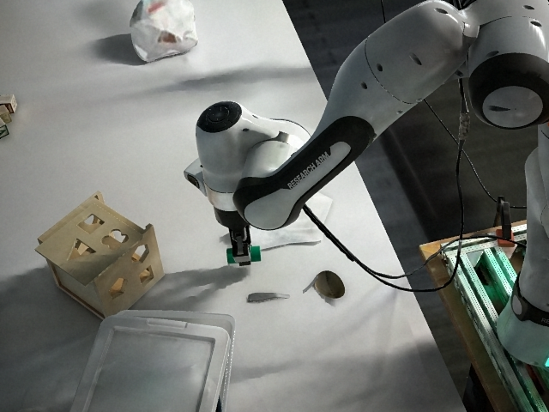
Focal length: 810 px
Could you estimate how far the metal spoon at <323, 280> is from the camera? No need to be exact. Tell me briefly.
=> About 1.5 meters.
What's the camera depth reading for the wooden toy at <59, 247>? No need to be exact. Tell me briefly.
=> 1.4 meters or so.
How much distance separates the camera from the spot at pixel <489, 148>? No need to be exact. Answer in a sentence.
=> It's 3.2 meters away.
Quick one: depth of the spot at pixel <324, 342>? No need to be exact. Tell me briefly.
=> Estimated at 1.4 meters.
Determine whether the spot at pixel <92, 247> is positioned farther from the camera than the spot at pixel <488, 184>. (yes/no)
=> no
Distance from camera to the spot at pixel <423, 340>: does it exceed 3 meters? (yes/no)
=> no
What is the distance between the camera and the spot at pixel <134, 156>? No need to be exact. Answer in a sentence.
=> The depth is 1.7 meters.
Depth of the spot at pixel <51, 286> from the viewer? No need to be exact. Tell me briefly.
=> Roughly 1.5 meters from the viewpoint.
